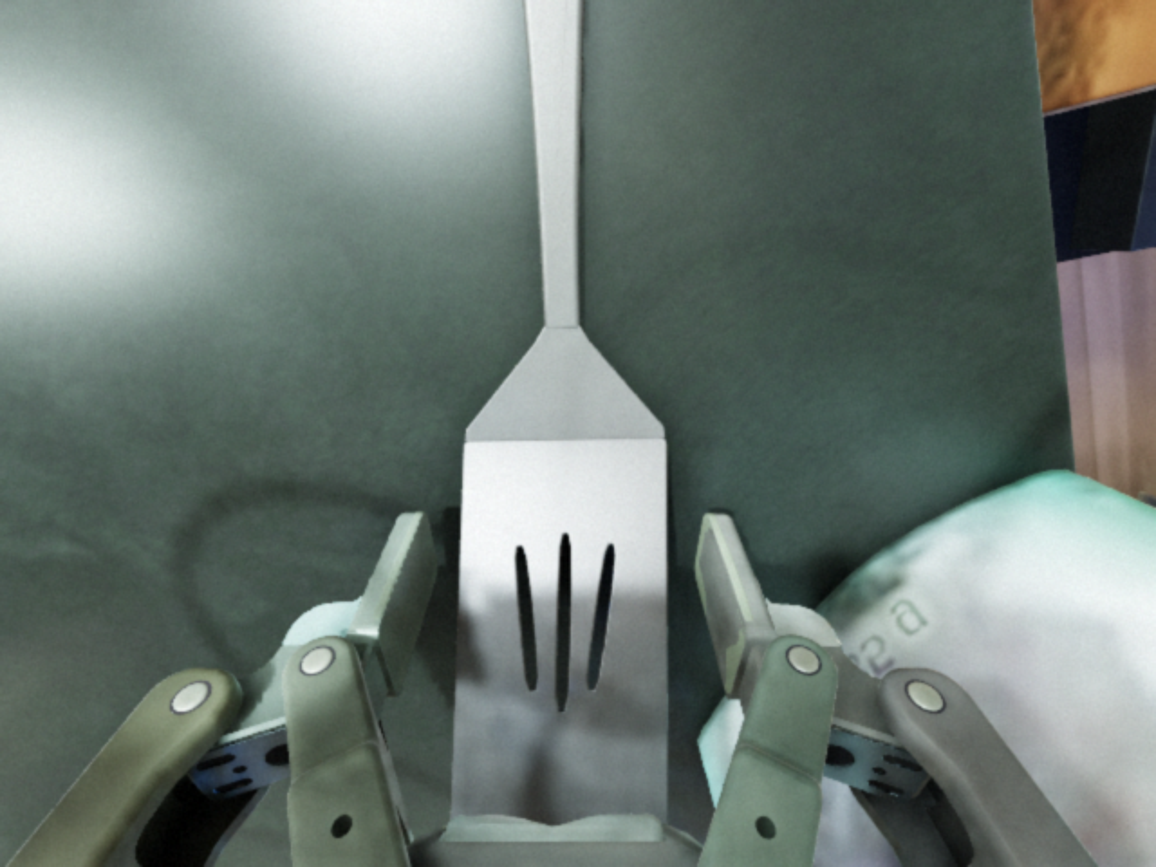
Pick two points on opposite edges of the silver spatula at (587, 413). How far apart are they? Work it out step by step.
Physical span ≈ 4.5 cm
Opposite edges: (479, 413), (652, 413)
Span in pixels = 652 - 479 = 173 px
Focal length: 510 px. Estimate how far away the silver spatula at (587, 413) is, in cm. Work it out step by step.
Distance = focal length × physical span / span in pixels = 510 × 4.5 / 173 = 13.3 cm
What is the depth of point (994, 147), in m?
0.113
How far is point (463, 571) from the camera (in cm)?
13.0
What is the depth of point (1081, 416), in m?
0.942
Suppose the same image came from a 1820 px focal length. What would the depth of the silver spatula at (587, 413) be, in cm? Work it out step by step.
Distance = focal length × physical span / span in pixels = 1820 × 4.5 / 173 = 47.3 cm
